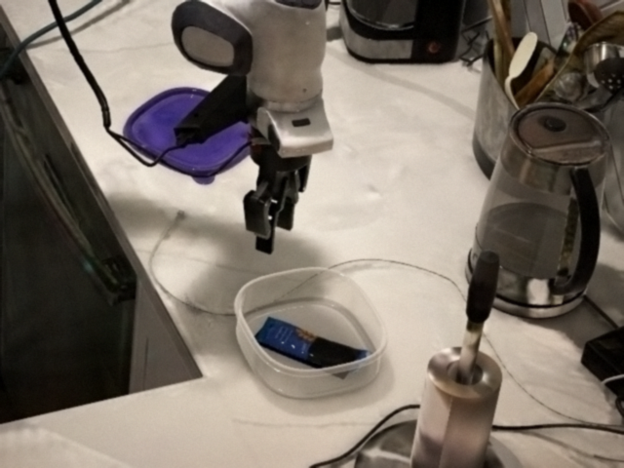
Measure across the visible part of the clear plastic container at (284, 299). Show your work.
Physical span ≈ 17.4 cm
Edges: (241, 347), (382, 318)
Apparent span = √((382 − 241)² + (347 − 318)²) = 144 px
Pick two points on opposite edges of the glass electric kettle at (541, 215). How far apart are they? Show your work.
Physical span ≈ 25.2 cm
Edges: (524, 303), (564, 104)
Apparent span = √((564 − 524)² + (303 − 104)²) = 203 px
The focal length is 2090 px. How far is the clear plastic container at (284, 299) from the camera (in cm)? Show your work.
Distance from the camera = focal length × physical span ÷ apparent span = 2090 × 17.4 ÷ 144 = 252.5 cm
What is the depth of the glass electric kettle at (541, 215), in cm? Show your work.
Distance from the camera = focal length × physical span ÷ apparent span = 2090 × 25.2 ÷ 203 = 259.4 cm
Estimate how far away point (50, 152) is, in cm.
303.4
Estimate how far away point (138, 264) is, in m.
2.649
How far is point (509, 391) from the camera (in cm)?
252.9
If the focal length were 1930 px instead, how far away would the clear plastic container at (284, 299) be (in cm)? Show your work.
Distance from the camera = focal length × physical span ÷ apparent span = 1930 × 17.4 ÷ 144 = 233.2 cm
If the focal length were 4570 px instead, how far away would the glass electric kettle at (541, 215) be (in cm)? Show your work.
Distance from the camera = focal length × physical span ÷ apparent span = 4570 × 25.2 ÷ 203 = 567.3 cm
